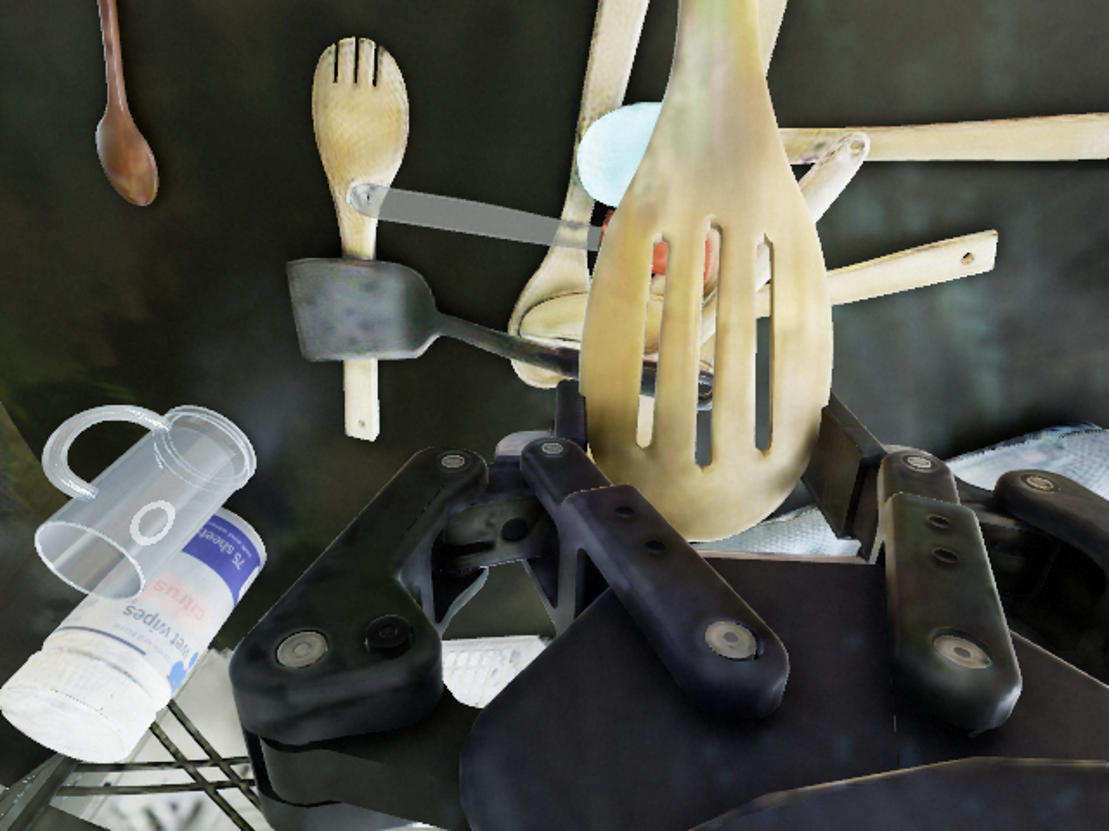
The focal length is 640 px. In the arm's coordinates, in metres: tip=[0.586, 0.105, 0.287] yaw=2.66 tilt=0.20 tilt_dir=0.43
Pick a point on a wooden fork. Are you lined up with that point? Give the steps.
Wooden fork: pixel (345, 144)
Going straight down, the gripper lands at: (684, 172)
Offset right in the image ~ -0.217 m
Offset up in the image ~ 0.005 m
Image right, in the arm's axes = (cos(yaw), sin(yaw)) = (cos(2.66), sin(2.66)) = (-0.886, 0.463)
Image up, in the arm's axes = (-sin(yaw), cos(yaw)) = (-0.463, -0.886)
Move = offset right * image right + offset up * image up = -0.217 * (-0.886, 0.463) + 0.005 * (-0.463, -0.886) = (0.190, -0.105) m
Goal = tip + move = (0.586, 0.105) + (0.190, -0.105) = (0.776, 0.000) m
Length of the move = sqrt(0.190**2 + (-0.105)**2) = 0.217 m
Lined up (within 0.02 m)? 0.217 >= 0.02, so no
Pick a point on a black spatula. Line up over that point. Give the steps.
Black spatula: pixel (330, 305)
Going straight down, the gripper lands at: (684, 172)
Offset right in the image ~ -0.242 m
Offset up in the image ~ -0.104 m
Image right, in the arm's axes = (cos(yaw), sin(yaw)) = (cos(2.66), sin(2.66)) = (-0.886, 0.463)
Image up, in the arm's axes = (-sin(yaw), cos(yaw)) = (-0.463, -0.886)
Move = offset right * image right + offset up * image up = -0.242 * (-0.886, 0.463) + (-0.104) * (-0.463, -0.886) = (0.263, -0.020) m
Goal = tip + move = (0.586, 0.105) + (0.263, -0.020) = (0.849, 0.085) m
Length of the move = sqrt(0.263**2 + (-0.020)**2) = 0.264 m
Lined up to begin with (within 0.02 m)? 0.264 >= 0.02, so no
